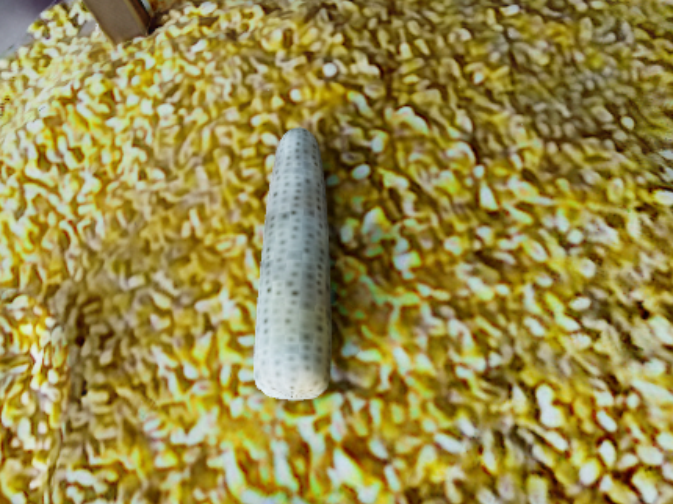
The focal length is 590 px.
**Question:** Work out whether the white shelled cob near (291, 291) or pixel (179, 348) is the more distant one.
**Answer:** Pixel (179, 348)

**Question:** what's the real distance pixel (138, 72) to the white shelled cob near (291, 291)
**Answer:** Approximately 22.5 centimetres

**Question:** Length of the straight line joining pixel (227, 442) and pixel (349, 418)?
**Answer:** Approximately 5.8 centimetres

